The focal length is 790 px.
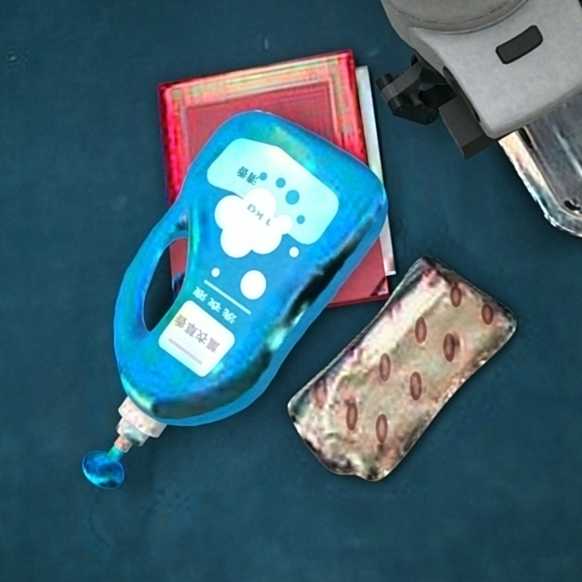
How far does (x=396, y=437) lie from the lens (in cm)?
55.0

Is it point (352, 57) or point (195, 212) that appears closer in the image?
point (195, 212)

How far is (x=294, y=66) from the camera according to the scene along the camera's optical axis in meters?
0.62

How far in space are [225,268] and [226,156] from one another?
0.261 feet

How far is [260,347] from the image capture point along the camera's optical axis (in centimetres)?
52.4

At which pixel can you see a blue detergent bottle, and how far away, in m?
(229, 328), 0.525 m

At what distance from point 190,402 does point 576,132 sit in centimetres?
34.4

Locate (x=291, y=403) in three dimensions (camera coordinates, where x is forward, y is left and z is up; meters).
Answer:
(0.577, -0.001, -0.082)

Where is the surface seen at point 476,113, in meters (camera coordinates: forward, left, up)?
(0.390, -0.091, 0.087)

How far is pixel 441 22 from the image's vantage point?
0.37 meters

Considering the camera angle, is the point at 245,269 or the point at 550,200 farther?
the point at 550,200

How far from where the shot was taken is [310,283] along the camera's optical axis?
526 millimetres

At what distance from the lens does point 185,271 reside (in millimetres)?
610

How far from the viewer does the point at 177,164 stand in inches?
24.71

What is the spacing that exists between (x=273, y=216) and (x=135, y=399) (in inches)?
6.09

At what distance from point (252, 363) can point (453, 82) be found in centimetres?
22.4

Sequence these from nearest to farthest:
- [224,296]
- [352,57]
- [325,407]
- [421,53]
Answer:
[421,53] → [224,296] → [325,407] → [352,57]

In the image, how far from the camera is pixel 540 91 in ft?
1.24

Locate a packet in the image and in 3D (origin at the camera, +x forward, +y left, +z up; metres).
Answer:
(341, 410), at (0.562, -0.036, -0.085)
